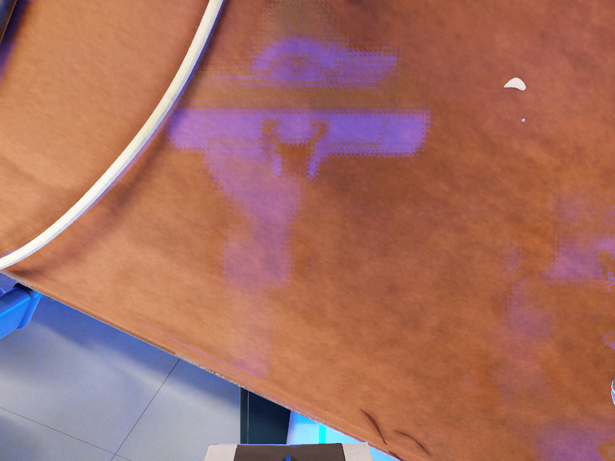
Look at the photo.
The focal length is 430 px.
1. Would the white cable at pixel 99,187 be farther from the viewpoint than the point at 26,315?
nope
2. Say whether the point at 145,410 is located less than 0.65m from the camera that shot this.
nope
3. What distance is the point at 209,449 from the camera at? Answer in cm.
7.6
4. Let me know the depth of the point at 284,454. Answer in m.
0.075
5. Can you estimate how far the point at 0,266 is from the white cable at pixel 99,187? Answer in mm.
57
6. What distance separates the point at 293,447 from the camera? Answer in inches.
3.1
